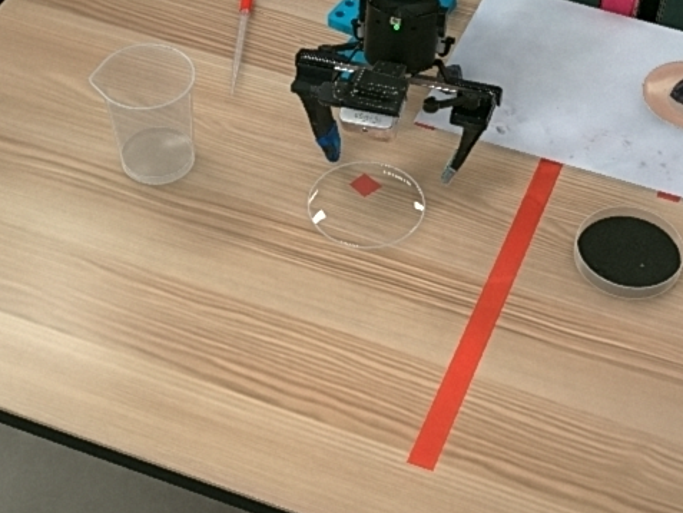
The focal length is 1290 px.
What is the Euclidean distance between the spot at (x=534, y=250) and the white paper sheet located at (x=586, y=129), in inches? Answer: Around 5.9 inches.
Find the distance between the clear cup located at (x=158, y=142) and the empty clear dish located at (x=350, y=197). In inches, please. Answer: About 6.3 inches apart.
Give me the range from the camera to the white paper sheet located at (x=586, y=129). In inches, please. Answer: Looks like 44.2 inches.
Work out how far the empty clear dish located at (x=350, y=197) is from the camera's viewpoint. In inches, please. Answer: It's roughly 41.9 inches from the lens.
Need depth of the clear cup located at (x=158, y=142) from the camera. In inches, please. Answer: I'd estimate 40.9 inches.
Depth check: is the spot at (x=33, y=391) in front of the spot at (x=186, y=52) from the camera's point of view? (yes/no) Answer: yes
Check whether the distance from the camera to the spot at (x=3, y=208) exceeds 82 inches. (yes/no) Answer: no
